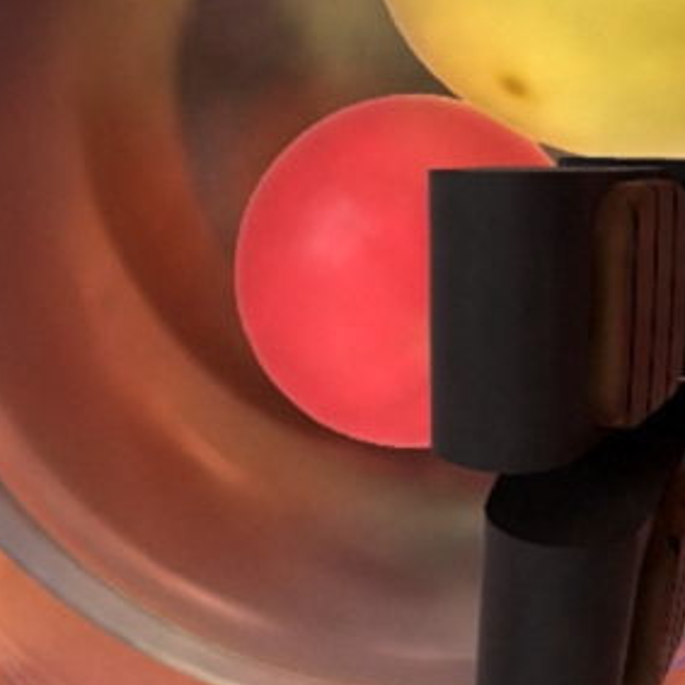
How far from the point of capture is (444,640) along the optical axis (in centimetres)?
13.9

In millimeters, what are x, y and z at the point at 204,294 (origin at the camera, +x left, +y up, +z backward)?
(28, 9, -149)

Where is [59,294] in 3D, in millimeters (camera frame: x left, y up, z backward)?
(49, 7, -124)

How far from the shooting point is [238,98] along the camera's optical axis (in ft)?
0.455

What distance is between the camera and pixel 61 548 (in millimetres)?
103

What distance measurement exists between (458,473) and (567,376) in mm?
124

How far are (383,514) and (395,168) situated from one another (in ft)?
0.266

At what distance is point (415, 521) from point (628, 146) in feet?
0.307

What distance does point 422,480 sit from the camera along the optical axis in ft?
0.540

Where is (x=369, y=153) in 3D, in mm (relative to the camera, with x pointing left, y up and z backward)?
(-4, 27, -107)

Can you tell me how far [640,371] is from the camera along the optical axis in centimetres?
4.9

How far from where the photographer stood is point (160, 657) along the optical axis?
114 millimetres

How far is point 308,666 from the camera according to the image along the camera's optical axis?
123mm

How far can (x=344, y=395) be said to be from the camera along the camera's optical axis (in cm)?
11.4

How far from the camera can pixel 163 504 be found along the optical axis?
128 mm
